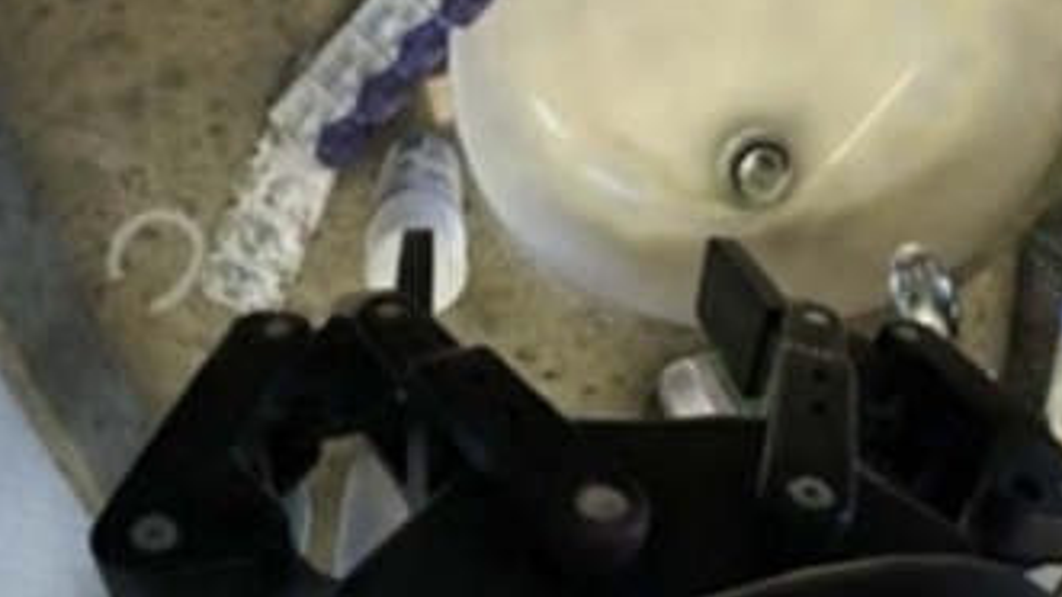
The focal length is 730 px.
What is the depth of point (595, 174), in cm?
48.6
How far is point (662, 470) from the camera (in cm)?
8.8
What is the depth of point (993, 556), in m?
0.076
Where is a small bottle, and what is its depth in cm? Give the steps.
Pixel: (402, 162)
Edge pixels: (379, 176), (458, 176)
Size in pixels = 458 - 379 = 79 px
Actual size ≈ 3.3 cm
Depth = focal length * actual size / size in pixels = 730 * 3.3 / 79 = 30.5 cm
